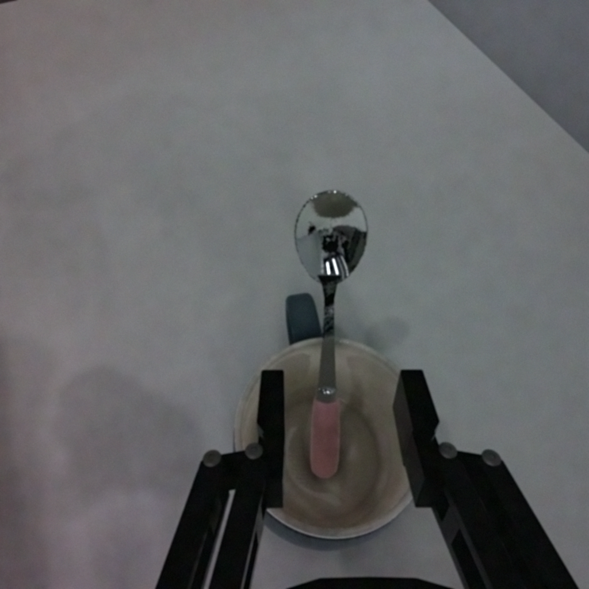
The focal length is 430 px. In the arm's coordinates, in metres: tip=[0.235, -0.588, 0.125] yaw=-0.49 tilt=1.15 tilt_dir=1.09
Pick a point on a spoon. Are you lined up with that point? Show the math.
Spoon: at (339, 215)
Spot straight below the gripper: (322, 448)
Error right in the image ≈ 0.002 m
Error up in the image ≈ 0.067 m
Image right, in the arm's axes = (cos(yaw), sin(yaw)) = (cos(-0.49), sin(-0.49)) = (0.882, -0.471)
Image up, in the arm's axes = (-sin(yaw), cos(yaw)) = (0.471, 0.882)
Move = error right * image right + error up * image up = 0.002 * (0.882, -0.471) + 0.067 * (0.471, 0.882) = (0.033, 0.058) m
New position = tip + move = (0.235, -0.588) + (0.033, 0.058) = (0.268, -0.530) m
Distance to move = sqrt(0.033^2 + 0.058^2) = 0.067 m
Lined up (within 0.02 m)? 0.067 >= 0.02, so no
